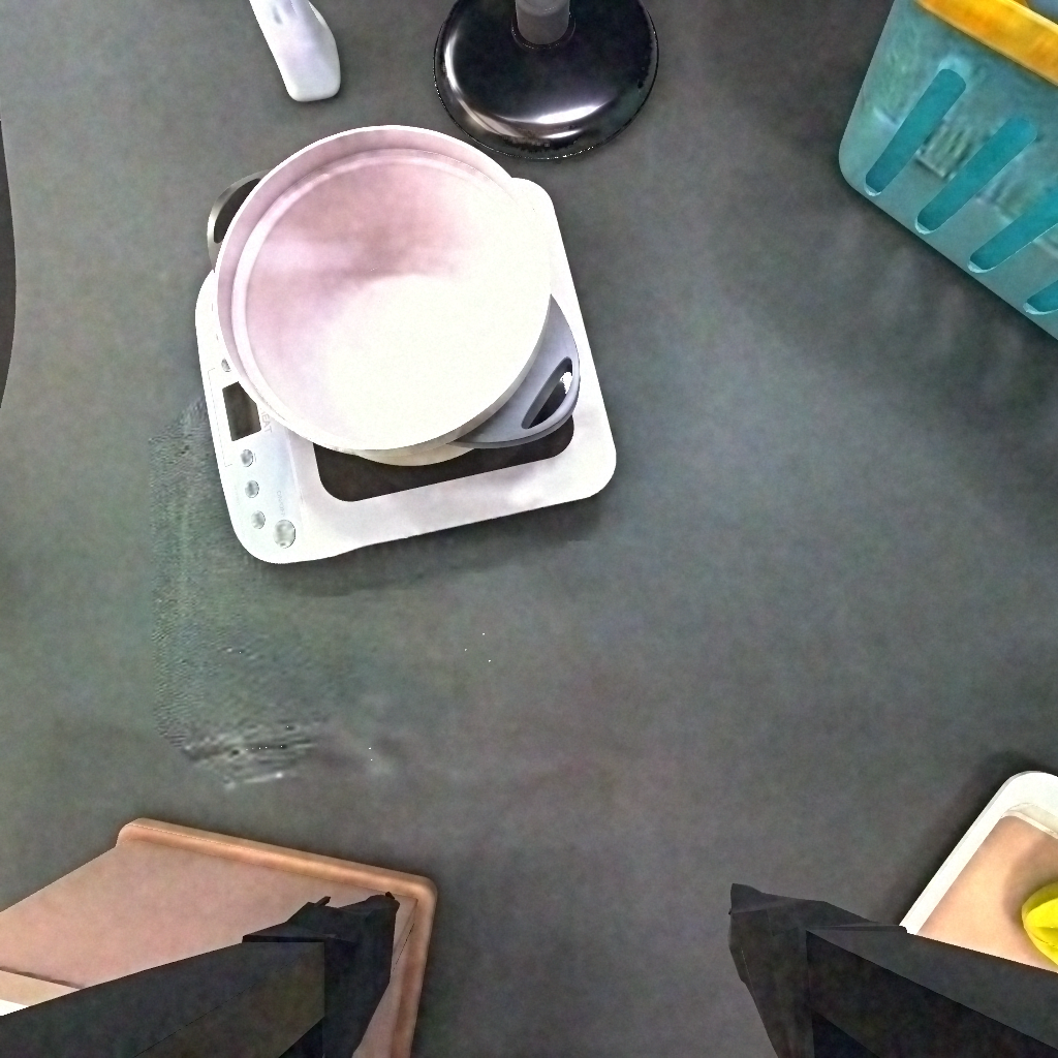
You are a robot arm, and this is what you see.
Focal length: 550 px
Would the white pot near 336,258 go between two walls 0.09 m apart? (Y/N)
Answer: N.
How far are the small white container near 303,61 and the white pot near 336,258 from each other? Round it.
Answer: 0.13 m.
How far is the small white container near 303,61 from me, looking through this camera? Round it.
Answer: 0.28 m.
